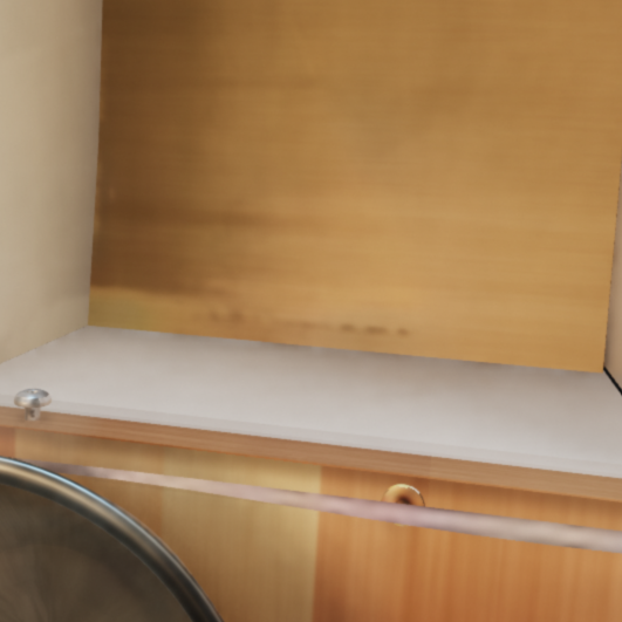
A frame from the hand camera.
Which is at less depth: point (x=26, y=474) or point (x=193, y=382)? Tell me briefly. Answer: Of point (x=26, y=474) and point (x=193, y=382), the one in front from the camera's view is point (x=26, y=474).
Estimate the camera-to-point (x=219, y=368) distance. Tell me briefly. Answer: From the lens, point (x=219, y=368) is about 222 millimetres away.
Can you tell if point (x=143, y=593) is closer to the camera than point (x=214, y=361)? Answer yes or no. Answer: yes
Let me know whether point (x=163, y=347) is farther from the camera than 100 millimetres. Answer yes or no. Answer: yes
